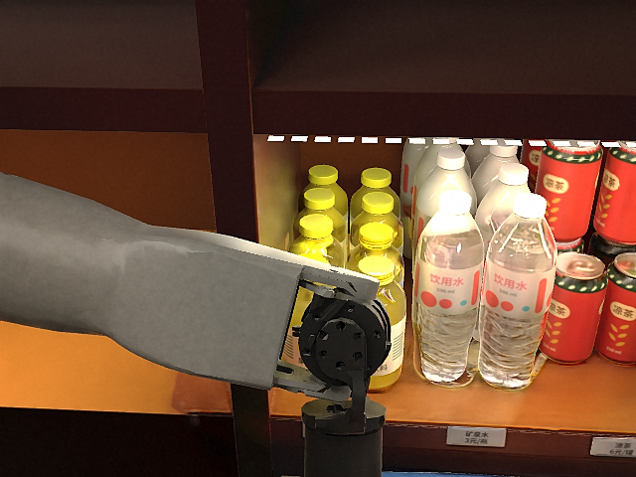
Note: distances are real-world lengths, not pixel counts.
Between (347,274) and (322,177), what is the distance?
1.428ft

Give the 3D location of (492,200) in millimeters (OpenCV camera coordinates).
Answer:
(188, -41, 794)

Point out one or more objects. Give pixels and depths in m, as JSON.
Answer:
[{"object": "water bottle", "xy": [455, 264], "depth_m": 0.733}]

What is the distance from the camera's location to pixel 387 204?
875 mm

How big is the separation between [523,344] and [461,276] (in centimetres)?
10.7

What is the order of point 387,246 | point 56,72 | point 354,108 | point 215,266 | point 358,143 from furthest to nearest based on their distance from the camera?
point 358,143 > point 387,246 > point 56,72 > point 354,108 > point 215,266

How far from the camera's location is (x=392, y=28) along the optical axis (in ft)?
2.494

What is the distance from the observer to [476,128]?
60.2 centimetres

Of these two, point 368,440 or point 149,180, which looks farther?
point 149,180

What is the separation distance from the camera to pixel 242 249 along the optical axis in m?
0.506

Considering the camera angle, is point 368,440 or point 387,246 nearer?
point 368,440

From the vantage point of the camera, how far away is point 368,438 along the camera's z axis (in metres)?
0.519

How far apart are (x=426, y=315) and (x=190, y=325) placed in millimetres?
343

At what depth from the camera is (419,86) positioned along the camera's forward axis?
0.601 metres

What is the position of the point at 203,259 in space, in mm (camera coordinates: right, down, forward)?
(-77, 14, 493)

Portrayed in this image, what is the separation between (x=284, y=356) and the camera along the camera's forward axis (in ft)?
2.645

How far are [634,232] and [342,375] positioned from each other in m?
0.482

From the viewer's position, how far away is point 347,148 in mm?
1043
